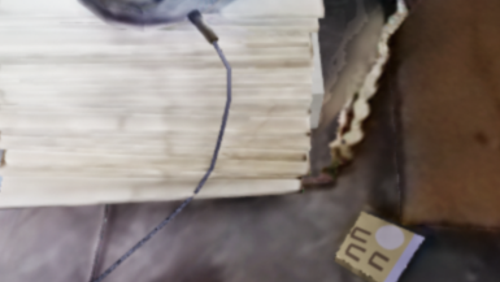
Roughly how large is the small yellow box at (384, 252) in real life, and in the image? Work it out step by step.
Real span ≈ 9.7 cm
Endpoints: (349, 231), (406, 266)
Span in the image = √((406 - 349)² + (266 - 231)²) = 67 px
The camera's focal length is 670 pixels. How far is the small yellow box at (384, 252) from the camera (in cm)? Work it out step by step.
Depth = focal length × real span / span in the image = 670 × 9.7 / 67 = 97.0 cm
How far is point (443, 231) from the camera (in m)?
1.05
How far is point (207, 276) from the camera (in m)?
0.97
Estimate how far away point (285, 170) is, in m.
0.92
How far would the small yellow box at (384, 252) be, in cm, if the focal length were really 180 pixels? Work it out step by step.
Depth = focal length × real span / span in the image = 180 × 9.7 / 67 = 26.1 cm
